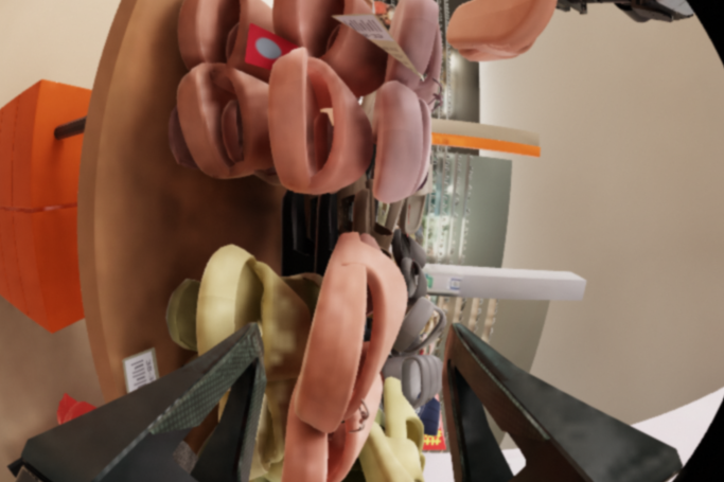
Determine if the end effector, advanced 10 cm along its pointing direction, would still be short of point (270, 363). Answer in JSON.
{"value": false}
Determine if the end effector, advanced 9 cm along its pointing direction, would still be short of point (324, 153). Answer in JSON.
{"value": true}
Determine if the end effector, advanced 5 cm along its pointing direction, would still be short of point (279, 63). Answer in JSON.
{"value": true}
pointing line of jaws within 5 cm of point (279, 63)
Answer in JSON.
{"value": false}
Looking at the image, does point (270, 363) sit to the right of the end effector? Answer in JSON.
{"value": false}
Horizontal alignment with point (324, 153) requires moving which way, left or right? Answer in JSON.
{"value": "left"}
